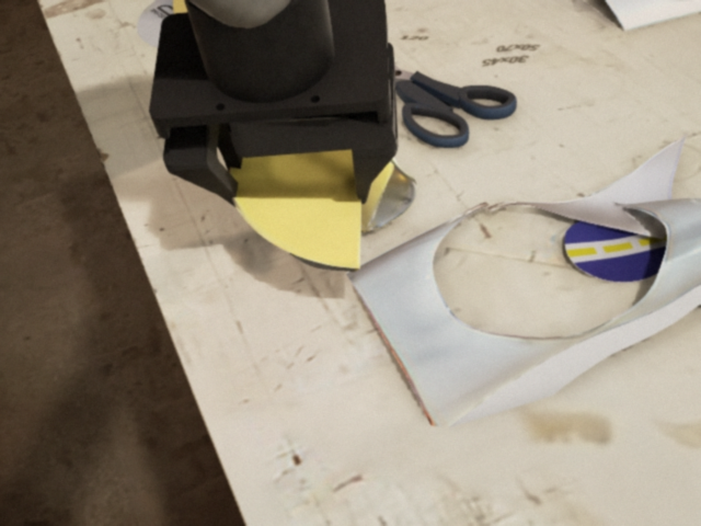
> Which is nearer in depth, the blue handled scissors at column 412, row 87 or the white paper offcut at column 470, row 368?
the white paper offcut
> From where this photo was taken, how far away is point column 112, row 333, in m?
approx. 1.934 m
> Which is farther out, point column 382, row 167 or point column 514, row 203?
point column 514, row 203
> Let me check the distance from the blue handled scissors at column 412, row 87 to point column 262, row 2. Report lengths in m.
approx. 0.284 m
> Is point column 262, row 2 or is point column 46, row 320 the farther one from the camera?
point column 46, row 320
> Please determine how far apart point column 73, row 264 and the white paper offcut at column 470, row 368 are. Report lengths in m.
approx. 1.794 m
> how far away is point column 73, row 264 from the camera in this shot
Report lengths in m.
approx. 2.119 m
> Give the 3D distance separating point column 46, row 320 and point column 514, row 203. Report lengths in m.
approx. 1.625 m
